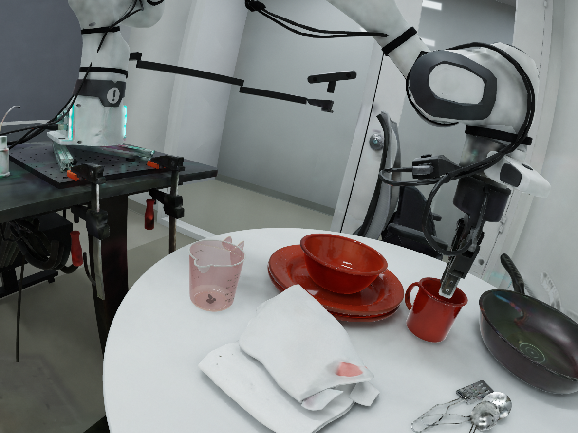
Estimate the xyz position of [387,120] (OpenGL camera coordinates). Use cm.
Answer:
(39.5, 38.3, -119.7)

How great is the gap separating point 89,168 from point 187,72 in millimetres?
664

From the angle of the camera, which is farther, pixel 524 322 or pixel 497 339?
pixel 524 322

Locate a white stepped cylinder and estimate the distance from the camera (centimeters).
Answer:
[1, 159], 41.4 centimeters

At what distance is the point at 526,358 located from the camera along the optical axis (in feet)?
1.154

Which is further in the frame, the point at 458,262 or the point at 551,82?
the point at 551,82

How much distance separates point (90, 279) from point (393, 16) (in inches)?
30.11

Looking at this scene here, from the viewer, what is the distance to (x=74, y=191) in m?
0.443

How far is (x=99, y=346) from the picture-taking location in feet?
3.683

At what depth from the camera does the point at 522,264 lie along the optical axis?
1.366 metres

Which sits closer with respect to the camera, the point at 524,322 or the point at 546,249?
the point at 524,322

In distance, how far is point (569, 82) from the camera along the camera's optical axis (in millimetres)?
1106

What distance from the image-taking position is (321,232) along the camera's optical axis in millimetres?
879

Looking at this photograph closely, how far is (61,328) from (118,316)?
116.5 centimetres

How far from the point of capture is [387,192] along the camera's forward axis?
4.058 feet

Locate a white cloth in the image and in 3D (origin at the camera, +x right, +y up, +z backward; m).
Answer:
(316,360), at (0.030, -0.154, -0.316)

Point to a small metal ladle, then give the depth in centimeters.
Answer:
(489, 416), 29.2 centimeters

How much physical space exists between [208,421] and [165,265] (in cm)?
32.6

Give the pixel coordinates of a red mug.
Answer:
(423,315)

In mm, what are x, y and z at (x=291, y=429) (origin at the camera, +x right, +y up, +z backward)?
(3, -198, -251)

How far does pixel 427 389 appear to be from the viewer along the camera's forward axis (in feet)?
1.169

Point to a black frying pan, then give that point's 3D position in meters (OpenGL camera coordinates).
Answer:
(554, 369), at (0.501, -0.282, -0.403)

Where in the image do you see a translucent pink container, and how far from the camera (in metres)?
(211, 288), 0.416 metres
